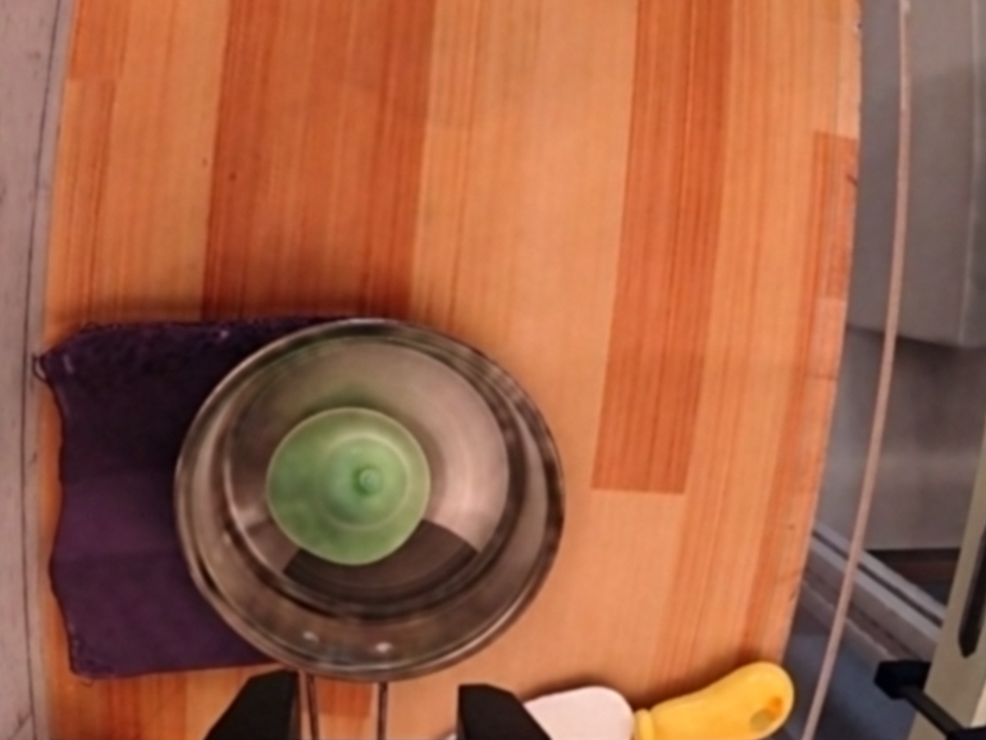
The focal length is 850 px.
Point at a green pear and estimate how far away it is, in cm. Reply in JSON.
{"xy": [351, 476], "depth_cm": 18.6}
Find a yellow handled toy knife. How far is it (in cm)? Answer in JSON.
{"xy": [576, 724], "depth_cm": 25.1}
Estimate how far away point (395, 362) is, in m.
0.23
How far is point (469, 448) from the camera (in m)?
0.23
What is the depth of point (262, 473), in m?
0.23
